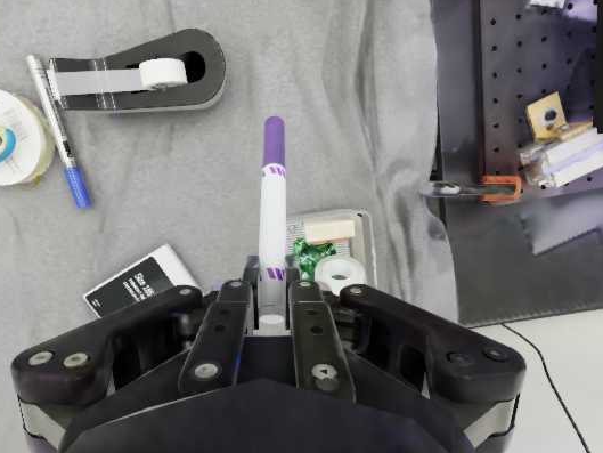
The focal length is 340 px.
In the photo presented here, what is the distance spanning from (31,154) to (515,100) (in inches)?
20.44

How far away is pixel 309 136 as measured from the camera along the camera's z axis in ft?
1.275

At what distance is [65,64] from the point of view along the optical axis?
0.298 metres

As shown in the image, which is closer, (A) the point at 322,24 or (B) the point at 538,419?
(A) the point at 322,24

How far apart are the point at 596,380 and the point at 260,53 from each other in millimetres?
1091

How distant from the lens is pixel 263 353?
0.090 m

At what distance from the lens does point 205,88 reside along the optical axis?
311 mm

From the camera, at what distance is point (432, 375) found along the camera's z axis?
8.8cm

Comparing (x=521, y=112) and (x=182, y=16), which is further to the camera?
(x=521, y=112)

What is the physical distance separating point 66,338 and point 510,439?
0.397ft

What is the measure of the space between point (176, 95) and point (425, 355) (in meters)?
0.310

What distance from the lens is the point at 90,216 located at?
386 millimetres

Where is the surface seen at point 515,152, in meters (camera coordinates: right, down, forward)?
(0.233, -0.081, 0.398)

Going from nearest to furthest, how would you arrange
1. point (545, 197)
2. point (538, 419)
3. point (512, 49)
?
1. point (512, 49)
2. point (545, 197)
3. point (538, 419)

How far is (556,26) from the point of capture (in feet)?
1.225

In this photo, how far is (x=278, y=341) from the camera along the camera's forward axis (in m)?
0.096

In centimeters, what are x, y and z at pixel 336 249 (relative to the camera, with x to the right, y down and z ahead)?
(4.0, 2.7, 40.9)
